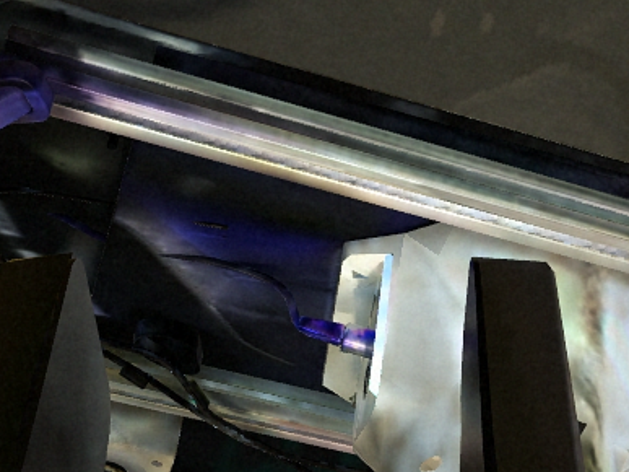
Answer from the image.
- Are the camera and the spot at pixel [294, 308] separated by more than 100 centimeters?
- No.
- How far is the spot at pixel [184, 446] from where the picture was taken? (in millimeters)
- 959 millimeters.
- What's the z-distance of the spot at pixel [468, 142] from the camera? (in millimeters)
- 633 millimeters.
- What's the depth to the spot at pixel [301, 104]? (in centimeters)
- 61.8 centimeters.
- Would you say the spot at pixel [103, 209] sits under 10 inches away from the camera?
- No.
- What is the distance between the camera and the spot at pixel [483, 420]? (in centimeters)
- 9.5 centimeters.
